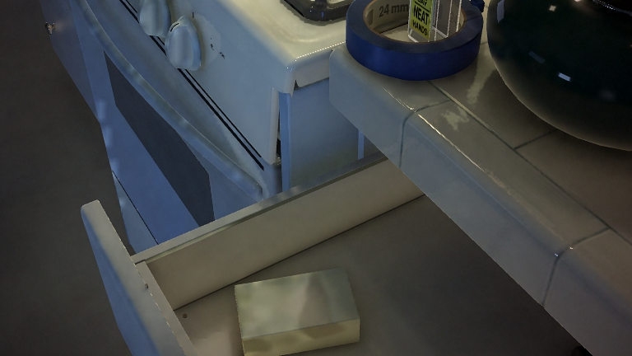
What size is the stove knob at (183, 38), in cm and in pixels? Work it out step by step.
True size ≈ 5.3 cm
Edges: (183, 15), (183, 68)
Size in the image = 68 - 15 = 53 px
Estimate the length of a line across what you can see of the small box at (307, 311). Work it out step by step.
True size ≈ 9.5 cm
Edges: (239, 323), (355, 304)
Size in the image = √((355 - 239)² + (323 - 304)²) = 118 px
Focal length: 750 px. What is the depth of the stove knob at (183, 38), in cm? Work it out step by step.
Depth = focal length × true size / size in the image = 750 × 5.3 / 53 = 75.0 cm
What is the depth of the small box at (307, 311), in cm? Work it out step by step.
Depth = focal length × true size / size in the image = 750 × 9.5 / 118 = 60.4 cm
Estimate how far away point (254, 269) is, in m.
0.679
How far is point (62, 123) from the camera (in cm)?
208.2
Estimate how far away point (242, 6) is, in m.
0.676
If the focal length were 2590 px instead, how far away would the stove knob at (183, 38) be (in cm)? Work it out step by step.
Depth = focal length × true size / size in the image = 2590 × 5.3 / 53 = 259.0 cm
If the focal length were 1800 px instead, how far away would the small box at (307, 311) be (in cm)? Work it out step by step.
Depth = focal length × true size / size in the image = 1800 × 9.5 / 118 = 144.9 cm
